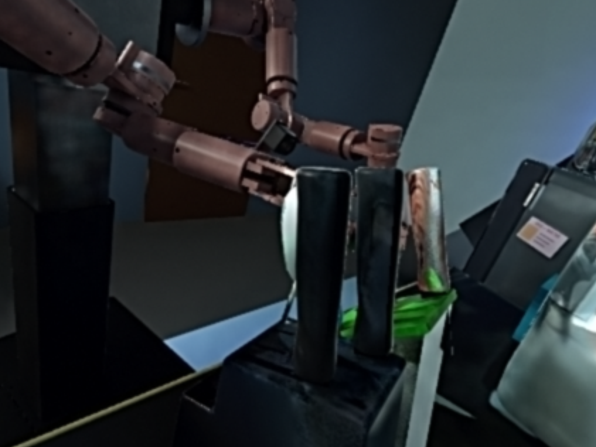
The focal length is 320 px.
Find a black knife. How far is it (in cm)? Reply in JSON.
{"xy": [323, 232], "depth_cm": 14.5}
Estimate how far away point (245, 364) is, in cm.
18.9
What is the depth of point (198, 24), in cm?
66.3
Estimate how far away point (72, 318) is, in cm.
71.7
